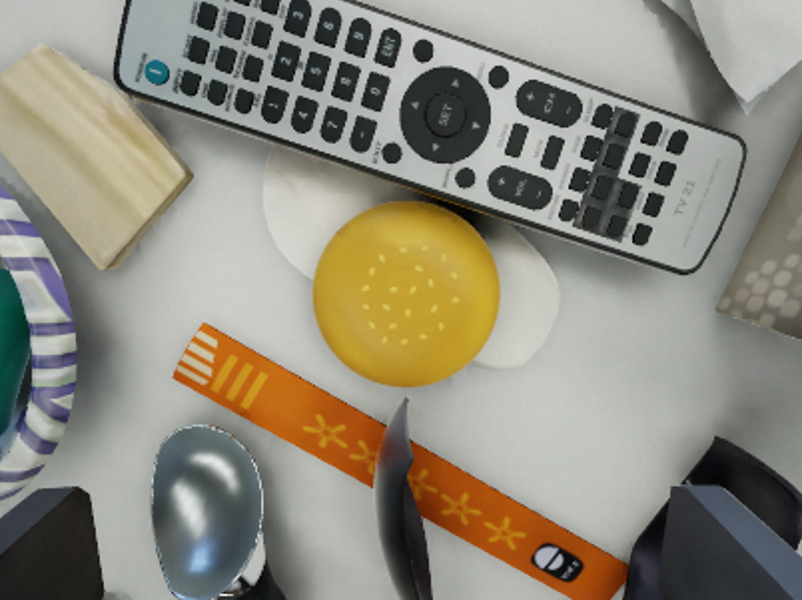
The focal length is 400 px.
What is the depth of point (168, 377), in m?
0.17
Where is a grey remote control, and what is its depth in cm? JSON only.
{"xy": [651, 174], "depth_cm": 13.1}
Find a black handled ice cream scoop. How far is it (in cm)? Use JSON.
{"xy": [232, 559], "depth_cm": 15.5}
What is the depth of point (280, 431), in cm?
16.8
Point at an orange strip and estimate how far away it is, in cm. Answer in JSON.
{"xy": [308, 419], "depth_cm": 16.6}
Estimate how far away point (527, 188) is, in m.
0.13
